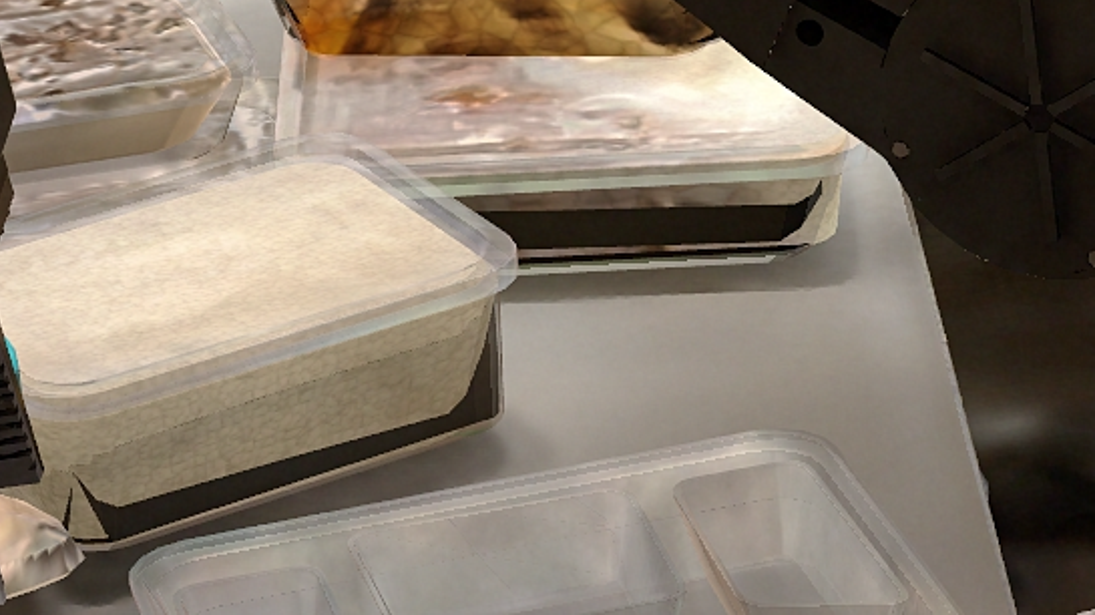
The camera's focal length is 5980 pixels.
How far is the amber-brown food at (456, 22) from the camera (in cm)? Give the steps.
True span ≈ 12.0 cm
Opposite edges: (303, 22), (679, 22)
Apparent span = 679 − 303 = 376 px
Depth = focal length × true span ÷ apparent span = 5980 × 12.0 ÷ 376 = 190.9 cm
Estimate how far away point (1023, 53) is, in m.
1.218
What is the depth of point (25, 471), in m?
1.431
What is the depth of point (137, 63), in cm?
186.2
